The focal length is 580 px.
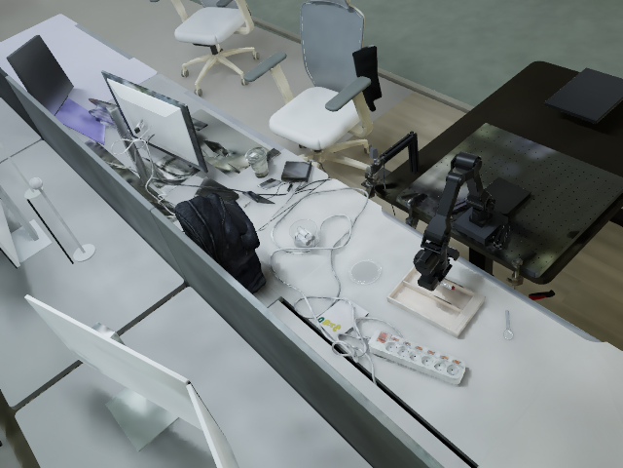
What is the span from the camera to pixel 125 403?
6.560 feet

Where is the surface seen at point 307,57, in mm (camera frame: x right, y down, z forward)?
(-27, -1070, 3540)

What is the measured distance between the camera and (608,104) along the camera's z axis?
7.997ft

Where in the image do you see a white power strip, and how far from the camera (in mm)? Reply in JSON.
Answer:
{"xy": [388, 346], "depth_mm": 1936}

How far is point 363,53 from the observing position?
319.2 centimetres

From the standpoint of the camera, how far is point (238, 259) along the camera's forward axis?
6.634 feet

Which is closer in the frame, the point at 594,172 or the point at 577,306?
the point at 594,172

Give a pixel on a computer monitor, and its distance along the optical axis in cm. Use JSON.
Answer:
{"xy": [164, 110], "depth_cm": 250.9}

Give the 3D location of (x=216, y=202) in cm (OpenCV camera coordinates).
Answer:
(-32.6, -10.9, 201.0)

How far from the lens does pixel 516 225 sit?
2.189 metres

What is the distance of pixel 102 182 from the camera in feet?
8.384

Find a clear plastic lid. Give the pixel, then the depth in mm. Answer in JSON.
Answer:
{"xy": [356, 271], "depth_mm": 2216}

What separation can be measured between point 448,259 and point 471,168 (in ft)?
1.118

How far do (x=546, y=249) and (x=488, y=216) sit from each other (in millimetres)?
232

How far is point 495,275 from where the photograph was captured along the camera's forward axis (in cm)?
297.8

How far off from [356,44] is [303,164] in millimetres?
960

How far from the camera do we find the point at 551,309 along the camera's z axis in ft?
9.128

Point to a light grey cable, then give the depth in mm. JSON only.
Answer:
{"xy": [365, 347], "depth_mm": 1943}

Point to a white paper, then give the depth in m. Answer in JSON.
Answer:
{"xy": [330, 322], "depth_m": 2.063}

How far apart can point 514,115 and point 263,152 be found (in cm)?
116.0

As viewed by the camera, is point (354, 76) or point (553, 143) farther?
point (354, 76)

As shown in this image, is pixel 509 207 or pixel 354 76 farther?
pixel 354 76
